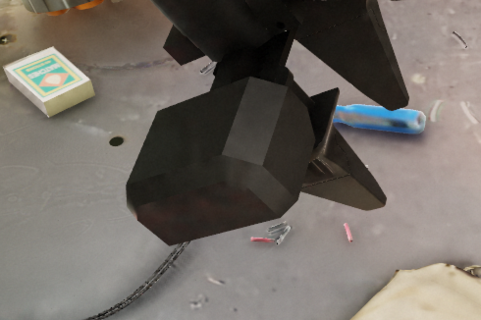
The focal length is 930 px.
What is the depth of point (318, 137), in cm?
31.6
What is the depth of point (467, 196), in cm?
53.4
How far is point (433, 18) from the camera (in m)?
0.654
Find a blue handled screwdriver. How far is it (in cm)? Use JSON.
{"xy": [352, 117], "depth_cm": 56.8}
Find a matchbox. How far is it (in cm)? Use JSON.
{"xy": [47, 84], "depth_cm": 59.1}
